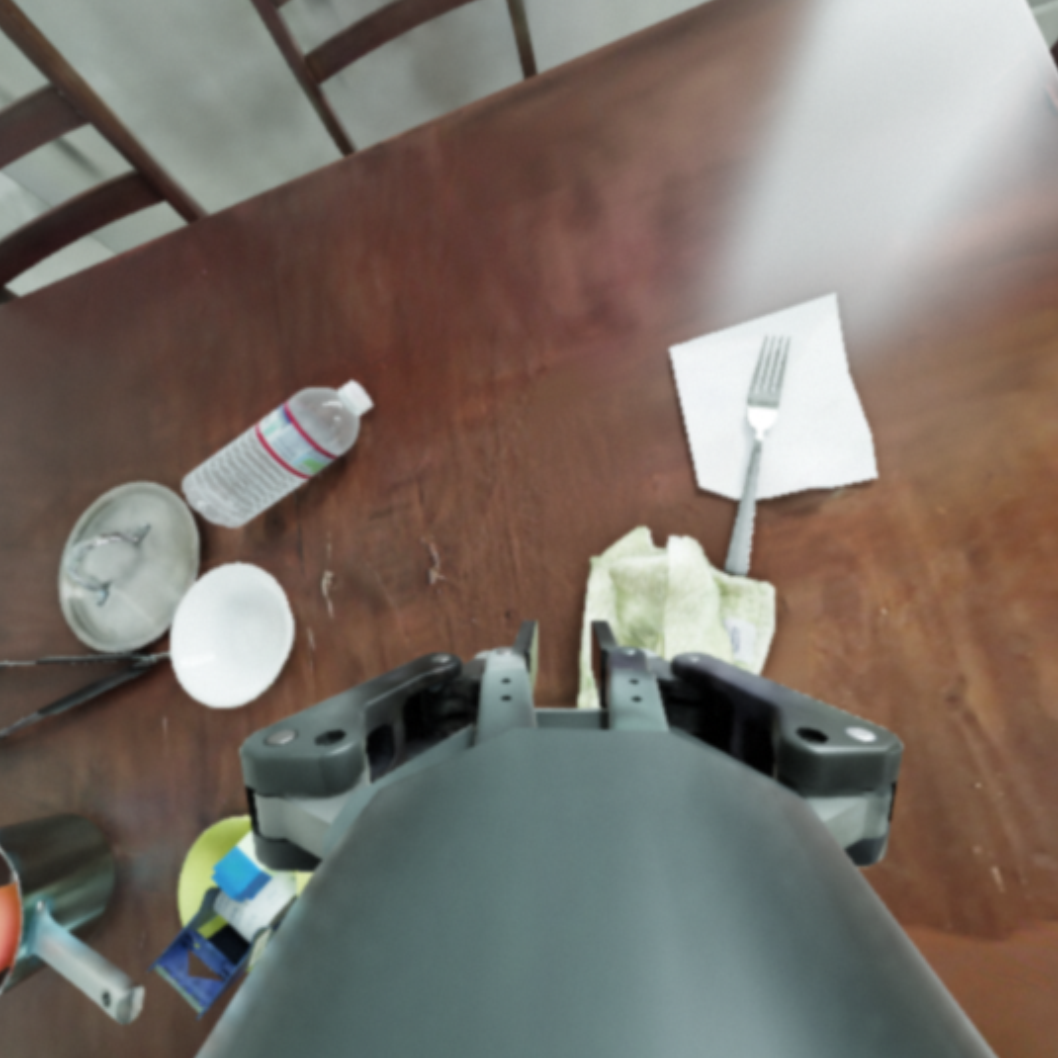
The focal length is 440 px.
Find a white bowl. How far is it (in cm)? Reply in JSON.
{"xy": [224, 625], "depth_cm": 46.0}
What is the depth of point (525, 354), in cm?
43.9
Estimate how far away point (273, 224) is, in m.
0.527
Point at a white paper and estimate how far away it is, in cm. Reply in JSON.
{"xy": [793, 459], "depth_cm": 37.2}
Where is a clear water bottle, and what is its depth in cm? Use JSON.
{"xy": [321, 418], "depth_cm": 40.8}
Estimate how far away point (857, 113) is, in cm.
40.5
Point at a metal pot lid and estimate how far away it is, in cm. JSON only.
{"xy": [145, 532], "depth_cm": 48.7}
